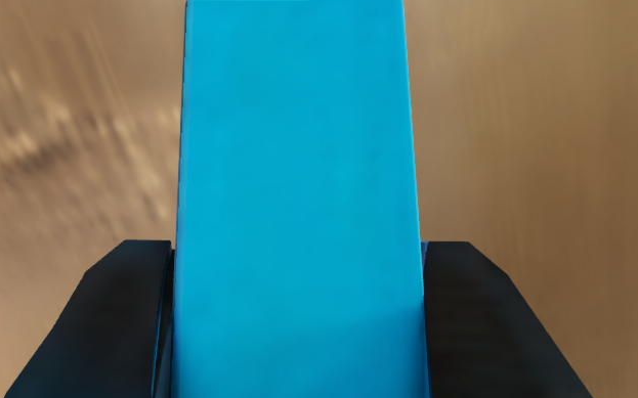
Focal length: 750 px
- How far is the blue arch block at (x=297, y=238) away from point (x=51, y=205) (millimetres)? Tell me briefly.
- The blue arch block at (x=297, y=238) and point (x=51, y=205) are 80 millimeters apart.
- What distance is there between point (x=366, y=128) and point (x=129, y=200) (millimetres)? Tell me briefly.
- Straight-line distance, point (x=366, y=128) to point (x=129, y=200): 77 millimeters.
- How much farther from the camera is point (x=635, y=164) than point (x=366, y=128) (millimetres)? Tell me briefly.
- Behind point (x=366, y=128), at a greater camera distance, sits point (x=635, y=164), by 114 millimeters.
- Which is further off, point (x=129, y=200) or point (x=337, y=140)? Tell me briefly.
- Of point (x=129, y=200) and point (x=337, y=140), the one with the larger depth is point (x=129, y=200).
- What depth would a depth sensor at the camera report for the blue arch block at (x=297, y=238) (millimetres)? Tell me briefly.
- In camera coordinates, the blue arch block at (x=297, y=238) has a depth of 92 millimeters.
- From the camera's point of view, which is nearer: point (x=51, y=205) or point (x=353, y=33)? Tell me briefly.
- The nearer to the camera, of point (x=51, y=205) and point (x=353, y=33), is point (x=353, y=33).
